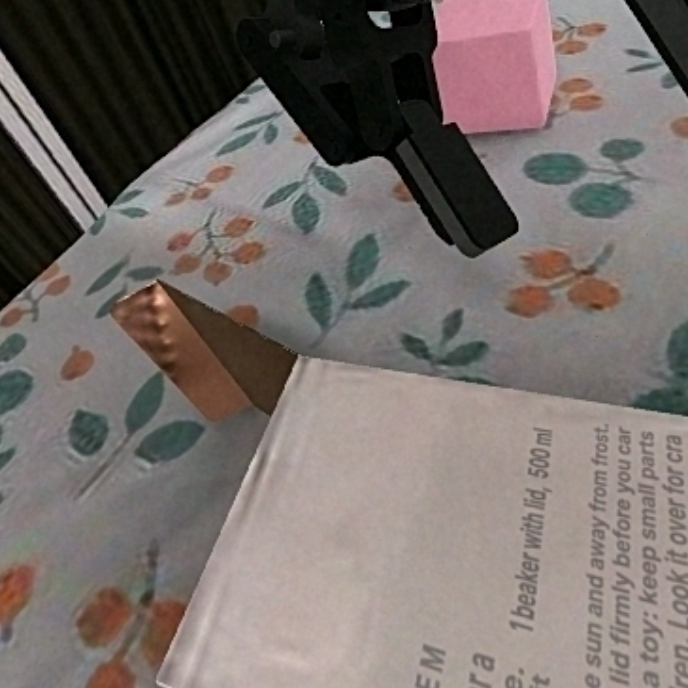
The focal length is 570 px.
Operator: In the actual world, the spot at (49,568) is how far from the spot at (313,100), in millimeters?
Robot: 227
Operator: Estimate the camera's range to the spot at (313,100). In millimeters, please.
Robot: 167
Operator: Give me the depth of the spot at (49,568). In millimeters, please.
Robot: 257
